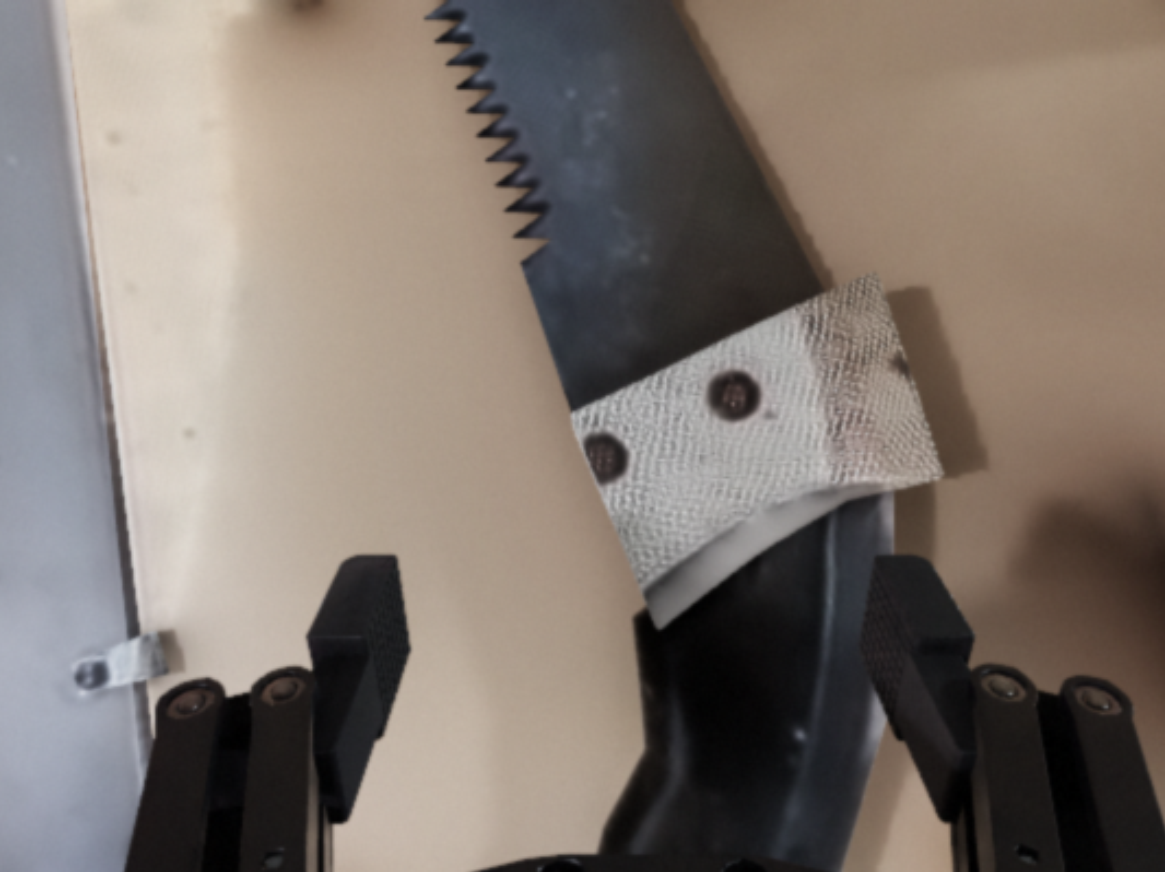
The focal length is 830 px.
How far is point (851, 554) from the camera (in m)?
0.165
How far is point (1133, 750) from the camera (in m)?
0.089
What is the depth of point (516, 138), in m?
0.197
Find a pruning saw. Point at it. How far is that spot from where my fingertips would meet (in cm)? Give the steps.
Where the fingertips would meet: at (635, 610), depth ≈ 12.4 cm
Pruning saw: at (661, 232), depth ≈ 19.3 cm
Ahead = object depth - fingertip depth = 19.3 - 12.4 = 6.9 cm
Right of the fingertips ≈ 0.8 cm
Down from the fingertips ≈ -7.4 cm
Straight-line distance = sqrt(ahead^2 + right^2 + down^2) = sqrt(6.9^2 + 0.8^2 + (-7.4)^2) = 10.1 cm
